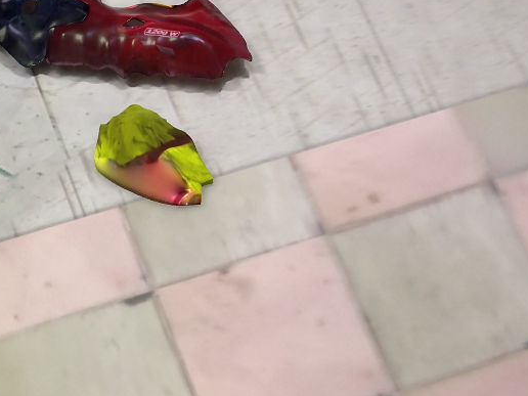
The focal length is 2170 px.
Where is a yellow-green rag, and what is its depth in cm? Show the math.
Location: (127, 137)
Endpoints: (99, 127), (201, 186)
Span in pixels = sqrt((201 - 99)**2 + (186 - 127)**2) = 118 px
True span ~ 19.9 cm
Depth = focal length * true span / span in pixels = 2170 * 19.9 / 118 = 366.0 cm
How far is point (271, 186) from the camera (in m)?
3.666
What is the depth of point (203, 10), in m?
3.803
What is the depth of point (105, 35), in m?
3.753
